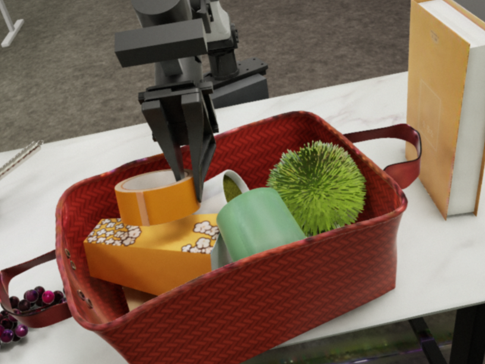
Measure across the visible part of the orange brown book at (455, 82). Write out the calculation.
Physical span ≈ 28.0 cm
Edges: (450, 215), (458, 4)
Span in the image = sqrt((458 - 450)^2 + (215 - 4)^2) = 211 px
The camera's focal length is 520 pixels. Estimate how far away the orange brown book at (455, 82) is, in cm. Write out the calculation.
Depth = focal length * physical span / span in the image = 520 * 28.0 / 211 = 69.0 cm
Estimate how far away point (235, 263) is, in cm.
50.4
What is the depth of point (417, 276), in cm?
66.3
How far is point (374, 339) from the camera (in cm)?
140.9
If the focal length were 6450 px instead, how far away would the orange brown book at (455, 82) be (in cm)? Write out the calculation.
Depth = focal length * physical span / span in the image = 6450 * 28.0 / 211 = 855.9 cm
